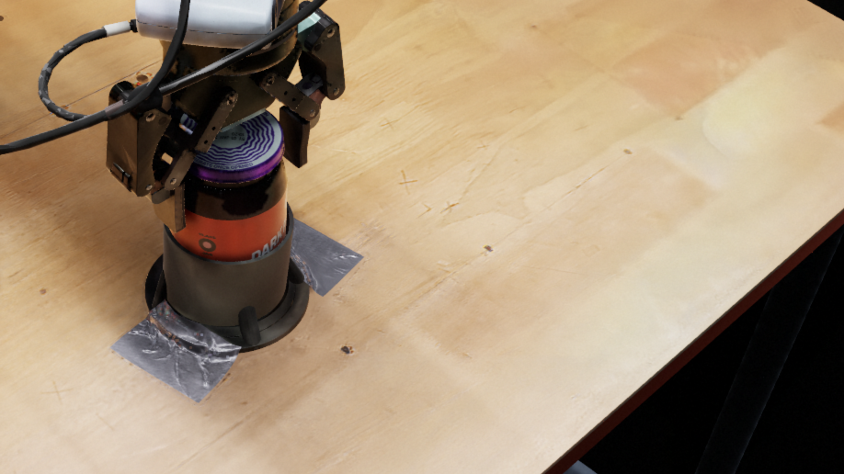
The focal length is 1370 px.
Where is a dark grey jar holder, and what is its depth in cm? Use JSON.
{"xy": [234, 314], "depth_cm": 85.8}
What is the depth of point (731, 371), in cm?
160.6
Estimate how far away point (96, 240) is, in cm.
91.5
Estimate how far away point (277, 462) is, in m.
0.81
